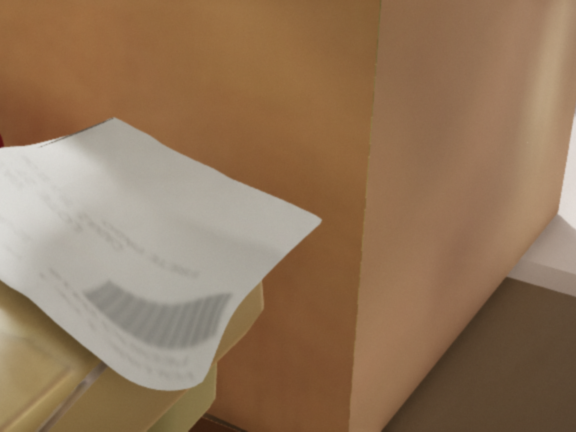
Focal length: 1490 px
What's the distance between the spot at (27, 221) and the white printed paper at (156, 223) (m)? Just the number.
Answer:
0.059
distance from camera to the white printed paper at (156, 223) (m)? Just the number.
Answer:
0.680
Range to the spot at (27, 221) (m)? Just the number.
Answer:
0.661
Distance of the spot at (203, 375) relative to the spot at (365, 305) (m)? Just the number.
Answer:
0.223
